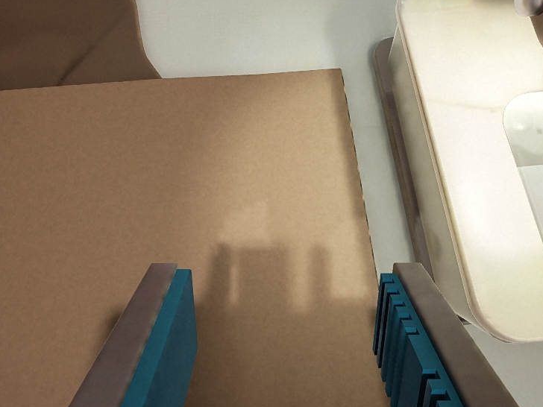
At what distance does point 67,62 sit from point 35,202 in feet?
0.320

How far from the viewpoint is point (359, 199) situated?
0.826 feet

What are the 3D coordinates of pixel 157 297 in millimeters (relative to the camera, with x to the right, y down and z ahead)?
(-21, 17, 81)

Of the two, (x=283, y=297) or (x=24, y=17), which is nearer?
(x=283, y=297)

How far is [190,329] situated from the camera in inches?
3.58

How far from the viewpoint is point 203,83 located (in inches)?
10.91

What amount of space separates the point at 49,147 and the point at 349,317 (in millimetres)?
200

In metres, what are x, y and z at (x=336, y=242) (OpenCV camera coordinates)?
(0.036, 0.022, 0.243)

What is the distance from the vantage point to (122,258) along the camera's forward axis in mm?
238

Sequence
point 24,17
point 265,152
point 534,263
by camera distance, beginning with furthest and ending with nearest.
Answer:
point 24,17, point 265,152, point 534,263

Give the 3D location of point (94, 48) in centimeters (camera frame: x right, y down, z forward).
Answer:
(-11.7, -10.3, 28.8)

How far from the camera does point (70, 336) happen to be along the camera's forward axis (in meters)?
0.223

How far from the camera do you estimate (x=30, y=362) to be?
8.61 inches

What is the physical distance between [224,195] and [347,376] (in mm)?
118

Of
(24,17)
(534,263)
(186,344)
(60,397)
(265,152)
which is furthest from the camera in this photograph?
(24,17)

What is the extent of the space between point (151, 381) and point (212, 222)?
0.607 ft

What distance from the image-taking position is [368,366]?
0.723 ft

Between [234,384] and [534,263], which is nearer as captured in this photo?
[534,263]

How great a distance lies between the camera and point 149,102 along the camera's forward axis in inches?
10.67

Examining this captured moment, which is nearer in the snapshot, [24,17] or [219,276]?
[219,276]

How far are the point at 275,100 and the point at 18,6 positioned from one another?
0.630 ft

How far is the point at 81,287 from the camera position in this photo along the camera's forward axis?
0.761 feet

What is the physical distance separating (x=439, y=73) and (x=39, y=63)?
246 millimetres
